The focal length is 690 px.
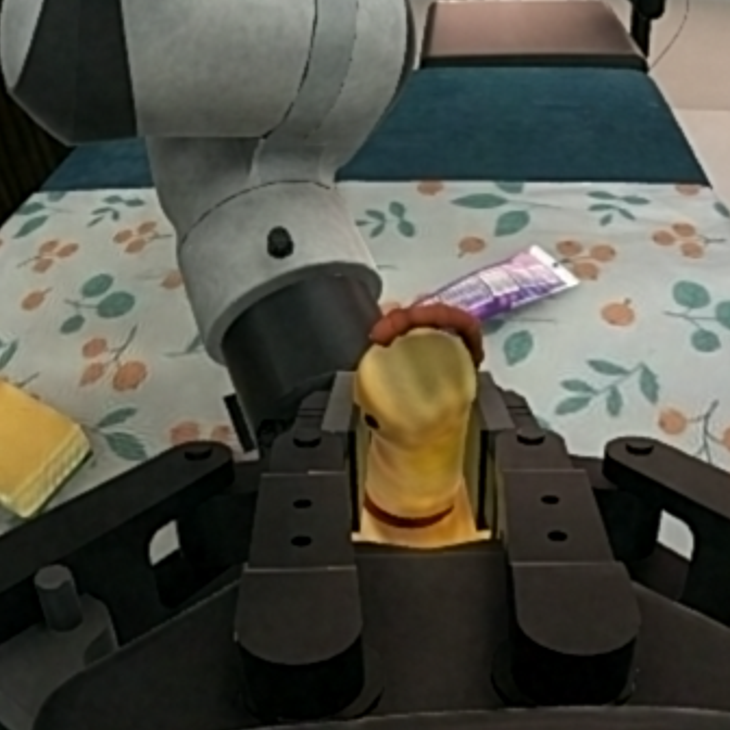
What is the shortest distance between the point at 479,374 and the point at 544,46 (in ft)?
4.36

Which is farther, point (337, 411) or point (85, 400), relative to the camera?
point (85, 400)

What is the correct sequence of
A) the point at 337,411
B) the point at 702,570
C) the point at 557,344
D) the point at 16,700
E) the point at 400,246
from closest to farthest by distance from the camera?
the point at 16,700 → the point at 702,570 → the point at 337,411 → the point at 557,344 → the point at 400,246

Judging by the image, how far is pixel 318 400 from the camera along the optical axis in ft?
0.49

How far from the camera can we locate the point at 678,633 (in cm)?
6.7

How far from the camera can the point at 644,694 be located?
59 mm

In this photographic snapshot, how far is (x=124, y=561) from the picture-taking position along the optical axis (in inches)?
3.66

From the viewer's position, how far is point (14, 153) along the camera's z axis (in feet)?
3.47

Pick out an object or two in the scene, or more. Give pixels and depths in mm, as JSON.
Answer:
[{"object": "purple tube", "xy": [518, 277], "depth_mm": 473}]

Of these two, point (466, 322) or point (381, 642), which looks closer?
point (381, 642)

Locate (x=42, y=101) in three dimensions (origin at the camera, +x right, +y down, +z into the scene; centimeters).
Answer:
(-11.8, -9.1, 21.6)

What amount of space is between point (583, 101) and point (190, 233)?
581 millimetres

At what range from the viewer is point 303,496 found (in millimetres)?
90

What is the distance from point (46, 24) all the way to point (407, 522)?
192mm

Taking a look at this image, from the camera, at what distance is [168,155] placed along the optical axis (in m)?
0.32

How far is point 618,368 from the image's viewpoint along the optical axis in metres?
0.42

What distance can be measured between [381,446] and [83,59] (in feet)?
0.53

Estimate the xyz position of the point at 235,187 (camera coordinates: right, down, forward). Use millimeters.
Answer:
(-58, -77, 292)
